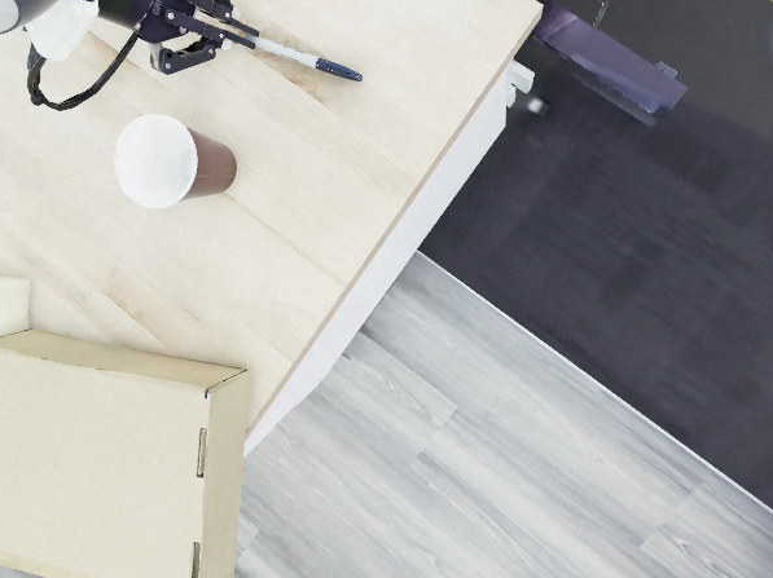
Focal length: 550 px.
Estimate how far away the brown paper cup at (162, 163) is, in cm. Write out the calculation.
Real size ≈ 11.4 cm
Endpoints: (118, 141), (219, 193)
Apparent size = √((219 − 118)² + (193 − 141)²) = 114 px
Distance = focal length × real size / apparent size = 550 × 11.4 / 114 = 55.0 cm
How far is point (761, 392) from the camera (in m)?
1.279
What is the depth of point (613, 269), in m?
1.340
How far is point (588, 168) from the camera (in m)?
1.337
